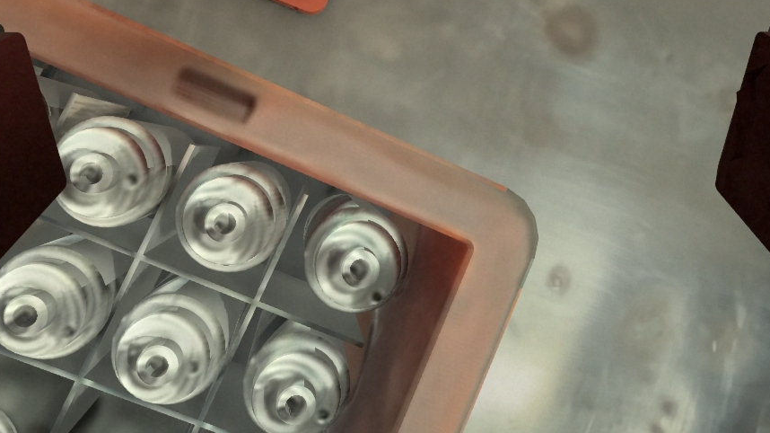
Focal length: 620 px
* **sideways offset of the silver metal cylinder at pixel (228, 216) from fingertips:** 56 millimeters left.
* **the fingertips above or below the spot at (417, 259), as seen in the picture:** Above.
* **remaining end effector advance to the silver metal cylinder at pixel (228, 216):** 103 millimeters.
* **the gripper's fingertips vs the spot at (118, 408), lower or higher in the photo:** Higher.
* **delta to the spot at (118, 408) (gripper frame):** 101 millimeters left, 159 millimeters down, 84 millimeters forward.
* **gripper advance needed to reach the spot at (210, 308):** 98 millimeters.
